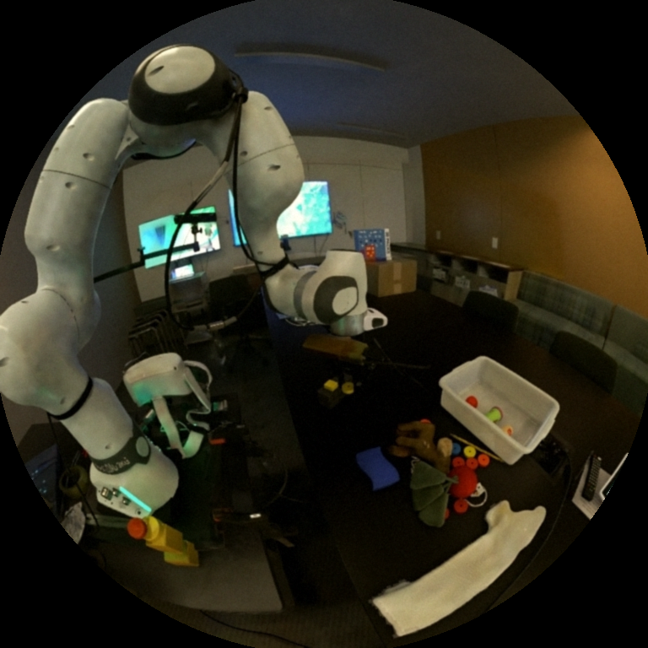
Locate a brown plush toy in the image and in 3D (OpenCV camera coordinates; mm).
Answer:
[415,440], at (224, 286, 477)

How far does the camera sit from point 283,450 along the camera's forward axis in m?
1.304

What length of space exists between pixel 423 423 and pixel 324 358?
0.320 meters

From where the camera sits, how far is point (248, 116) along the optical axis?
179mm

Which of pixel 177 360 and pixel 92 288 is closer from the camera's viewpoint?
pixel 92 288

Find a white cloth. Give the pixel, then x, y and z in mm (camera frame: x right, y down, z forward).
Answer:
(500,509), at (374, 392, 261)

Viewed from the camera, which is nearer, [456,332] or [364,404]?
[364,404]

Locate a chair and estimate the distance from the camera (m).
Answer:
[576, 357], 0.603 m

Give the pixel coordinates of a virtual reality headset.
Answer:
(148, 391)

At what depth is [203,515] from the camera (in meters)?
0.271

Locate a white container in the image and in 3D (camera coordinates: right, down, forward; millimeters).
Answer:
(481, 378), at (579, 200, 685)

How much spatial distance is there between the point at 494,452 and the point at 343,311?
567mm

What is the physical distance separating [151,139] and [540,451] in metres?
1.022

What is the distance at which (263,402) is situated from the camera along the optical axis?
1.740 metres

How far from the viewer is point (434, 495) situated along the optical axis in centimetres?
34.2

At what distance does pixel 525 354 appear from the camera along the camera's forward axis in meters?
0.788

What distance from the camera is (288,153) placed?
0.230 meters

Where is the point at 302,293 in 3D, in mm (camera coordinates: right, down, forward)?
(-36, -52, 380)

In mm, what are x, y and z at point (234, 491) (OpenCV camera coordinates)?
(-175, 329, 340)

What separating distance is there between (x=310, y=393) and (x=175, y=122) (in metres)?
0.777

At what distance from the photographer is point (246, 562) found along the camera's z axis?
206 millimetres

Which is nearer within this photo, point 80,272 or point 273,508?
point 80,272
